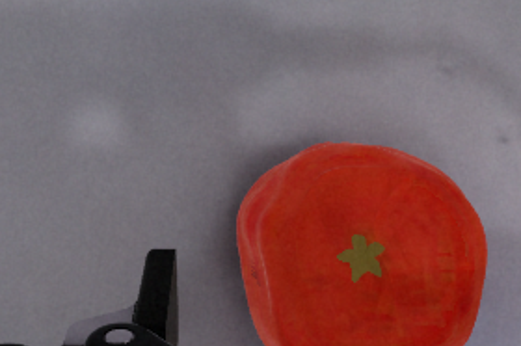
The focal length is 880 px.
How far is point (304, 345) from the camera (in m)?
0.207
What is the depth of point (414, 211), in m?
0.204
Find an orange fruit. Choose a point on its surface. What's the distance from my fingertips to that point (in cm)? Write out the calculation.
Where the fingertips would meet: at (363, 262), depth ≈ 20.6 cm
Orange fruit: at (339, 296), depth ≈ 20.1 cm
Ahead = object depth − fingertip depth = 20.1 − 20.6 = -0.5 cm
Right of the fingertips ≈ -0.6 cm
Down from the fingertips ≈ 0.7 cm
Total distance = √(ahead² + right² + down²) = √((-0.5)² + (-0.6)² + 0.7²) = 1.0 cm
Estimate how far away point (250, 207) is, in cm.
23.2
